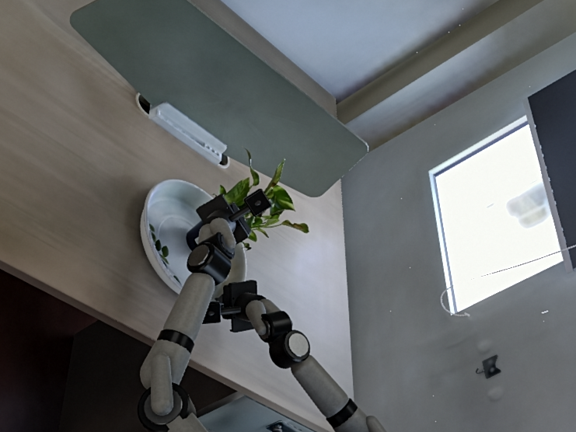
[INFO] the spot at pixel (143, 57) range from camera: 2.06 m.
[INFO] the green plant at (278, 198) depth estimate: 2.07 m.
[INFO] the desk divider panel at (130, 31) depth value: 2.01 m.
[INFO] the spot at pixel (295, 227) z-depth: 2.04 m.
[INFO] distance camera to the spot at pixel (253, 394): 2.01 m.
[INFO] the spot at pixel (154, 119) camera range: 2.16 m.
